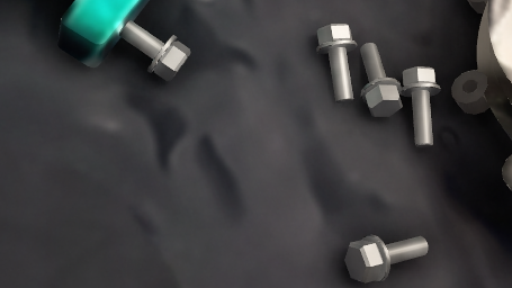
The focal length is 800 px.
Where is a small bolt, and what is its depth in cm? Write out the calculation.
Position in the image: (163, 56)
Opposite edges: (123, 25), (180, 67)
Apparent size = √((180 - 123)² + (67 - 25)²) = 71 px
True size ≈ 2.2 cm
Distance from the camera = focal length × true size / apparent size = 800 × 2.2 / 71 = 24.8 cm
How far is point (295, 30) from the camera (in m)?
0.284
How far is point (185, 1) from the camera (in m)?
0.278
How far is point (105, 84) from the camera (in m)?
0.253
